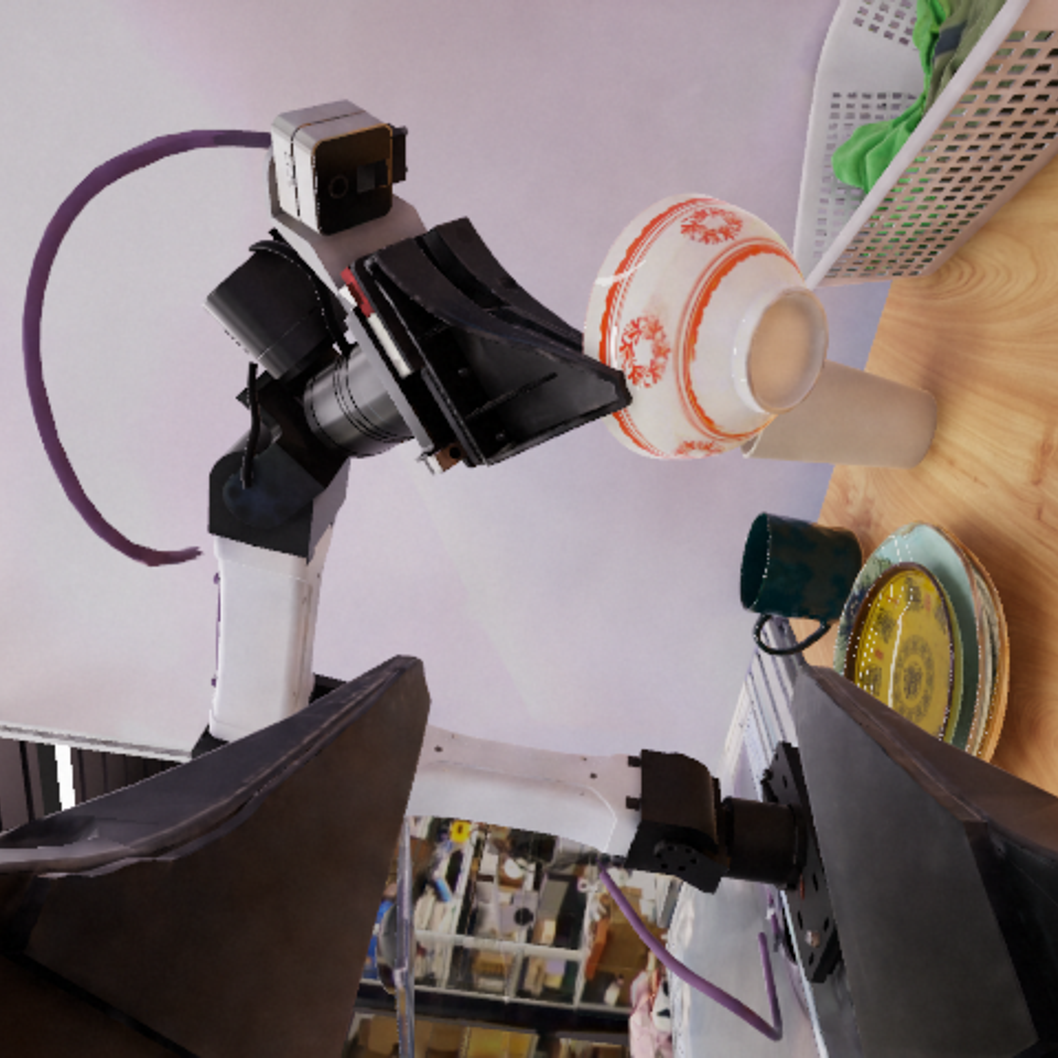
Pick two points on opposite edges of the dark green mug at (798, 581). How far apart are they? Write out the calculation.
True size ≈ 12.1 cm
Opposite edges: (783, 656), (811, 520)
Apparent size = √((811 - 783)² + (656 - 520)²) = 139 px
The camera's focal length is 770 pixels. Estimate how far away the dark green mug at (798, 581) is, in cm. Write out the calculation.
Depth = focal length · true size / apparent size = 770 · 12.1 / 139 = 67.0 cm
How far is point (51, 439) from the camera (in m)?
0.349
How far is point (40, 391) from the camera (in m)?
0.345
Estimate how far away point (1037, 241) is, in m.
0.475
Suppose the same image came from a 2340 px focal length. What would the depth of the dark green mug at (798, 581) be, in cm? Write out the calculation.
Depth = focal length · true size / apparent size = 2340 · 12.1 / 139 = 203.7 cm
